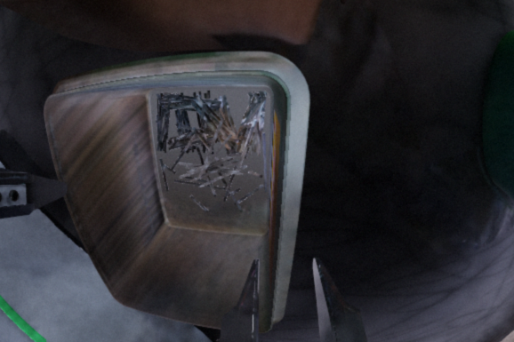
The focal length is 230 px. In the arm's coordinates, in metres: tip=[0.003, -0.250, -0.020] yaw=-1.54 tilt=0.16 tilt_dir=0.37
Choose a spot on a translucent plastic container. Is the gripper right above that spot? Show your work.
Translucent plastic container: at (193, 280)
Going straight down, the gripper lands at: (285, 236)
Error right in the picture ≈ -0.083 m
Error up in the picture ≈ -0.093 m
Picture right, in the arm's axes = (cos(yaw), sin(yaw)) = (cos(-1.54), sin(-1.54)) = (0.031, -1.000)
Picture up, in the arm's axes = (-sin(yaw), cos(yaw)) = (1.000, 0.031)
Move = error right × picture right + error up × picture up = -0.083 × (0.031, -1.000) + (-0.093) × (1.000, 0.031) = (-0.096, 0.080) m
New position = tip + move = (0.003, -0.250) + (-0.096, 0.080) = (-0.093, -0.170) m
Length of the move = √((-0.096)² + 0.080²) = 0.125 m
Lined up (within 0.02 m)? 0.125 ≥ 0.02, so no
